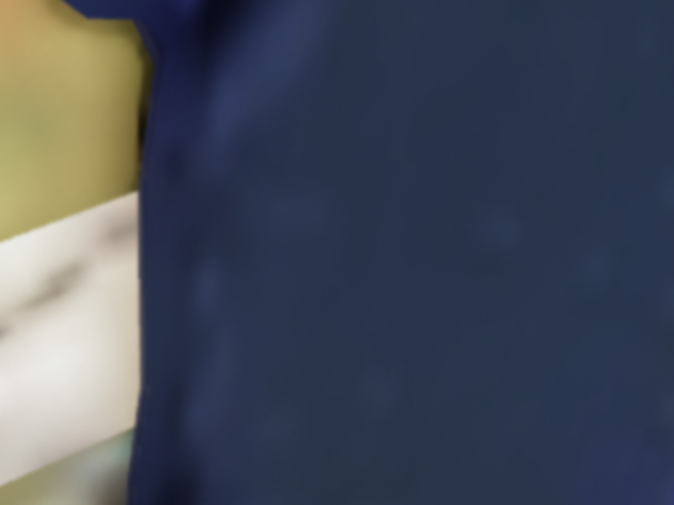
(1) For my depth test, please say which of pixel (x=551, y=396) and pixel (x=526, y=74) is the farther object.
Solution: pixel (x=551, y=396)
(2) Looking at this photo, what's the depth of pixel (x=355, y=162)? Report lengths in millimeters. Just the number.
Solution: 200
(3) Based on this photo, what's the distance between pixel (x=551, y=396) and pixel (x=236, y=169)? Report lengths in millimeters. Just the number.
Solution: 69
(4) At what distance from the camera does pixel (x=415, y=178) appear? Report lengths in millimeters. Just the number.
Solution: 202
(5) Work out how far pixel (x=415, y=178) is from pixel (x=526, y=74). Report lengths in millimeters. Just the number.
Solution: 22
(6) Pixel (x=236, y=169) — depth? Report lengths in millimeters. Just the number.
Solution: 203
